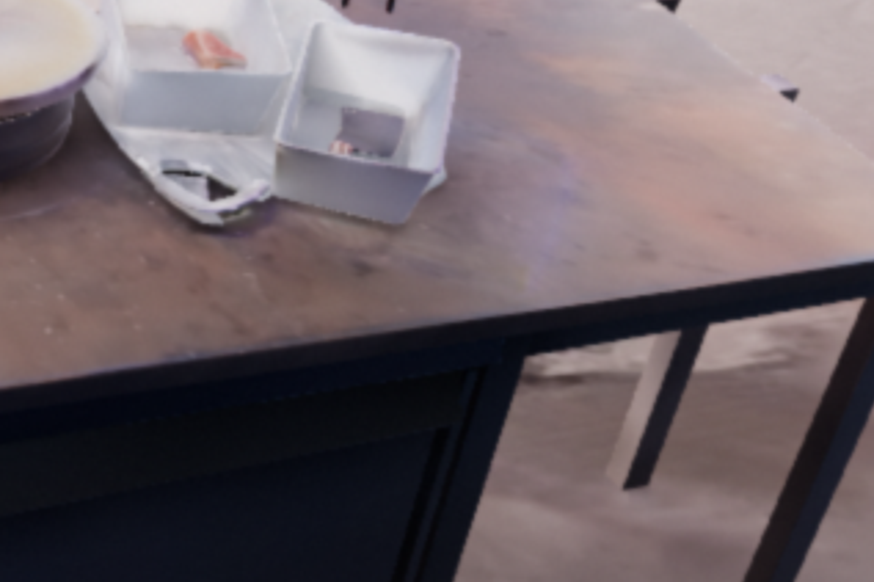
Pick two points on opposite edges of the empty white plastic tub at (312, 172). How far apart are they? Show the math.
Real size ≈ 21.8 cm
Edge pixels: (284, 106), (446, 137)
Size in the image = √((446 - 284)² + (137 - 106)²) = 165 px
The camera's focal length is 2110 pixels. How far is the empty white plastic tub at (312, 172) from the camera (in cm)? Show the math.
Distance from the camera = focal length · real size / size in the image = 2110 · 21.8 / 165 = 278.8 cm
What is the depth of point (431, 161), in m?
2.650
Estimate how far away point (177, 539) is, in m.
2.633
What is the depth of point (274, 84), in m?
2.735
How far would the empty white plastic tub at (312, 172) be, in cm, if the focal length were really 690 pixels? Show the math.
Distance from the camera = focal length · real size / size in the image = 690 · 21.8 / 165 = 91.2 cm
